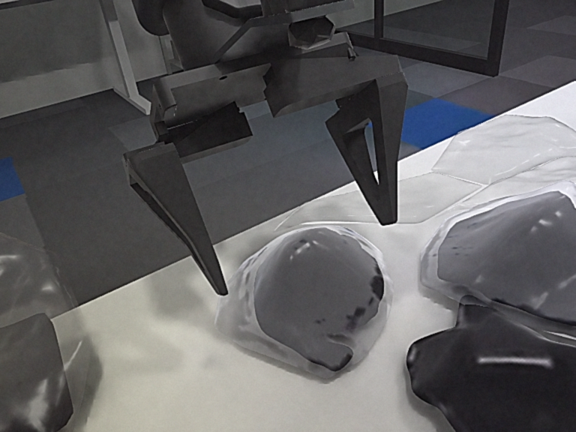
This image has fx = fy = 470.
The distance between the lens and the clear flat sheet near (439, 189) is 35.8 cm.
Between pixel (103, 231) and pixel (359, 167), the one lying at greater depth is pixel (103, 231).
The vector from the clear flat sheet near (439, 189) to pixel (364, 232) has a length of 7.1 cm.
